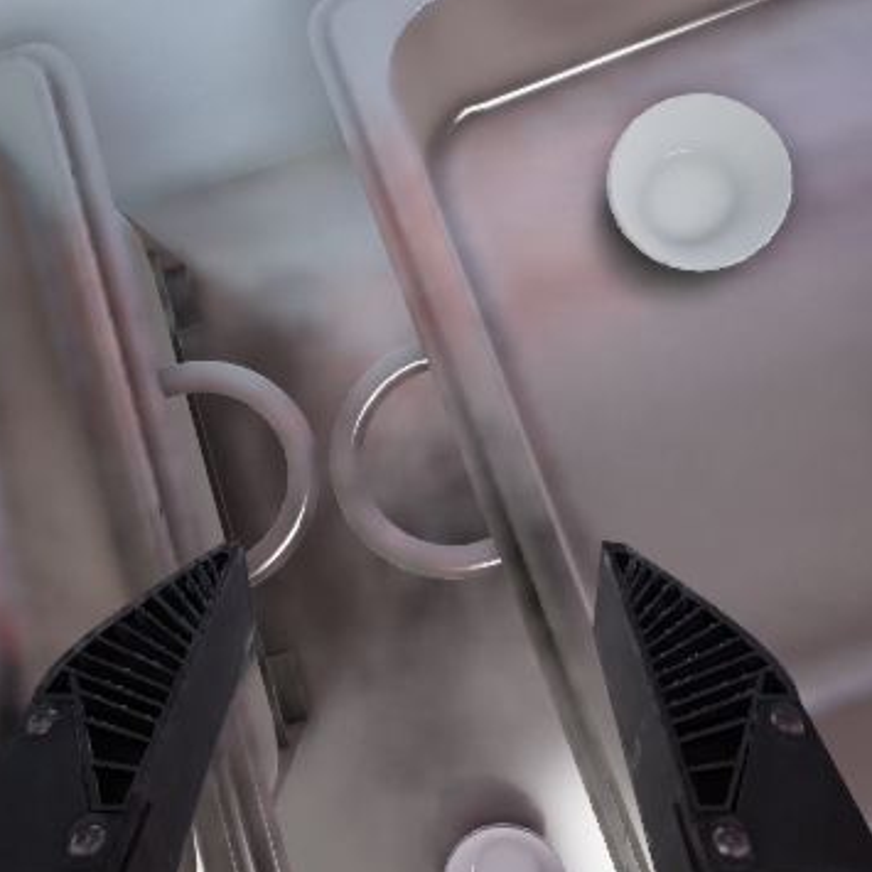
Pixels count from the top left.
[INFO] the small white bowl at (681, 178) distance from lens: 0.296m
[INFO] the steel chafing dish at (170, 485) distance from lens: 0.235m
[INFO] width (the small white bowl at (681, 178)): 0.071m
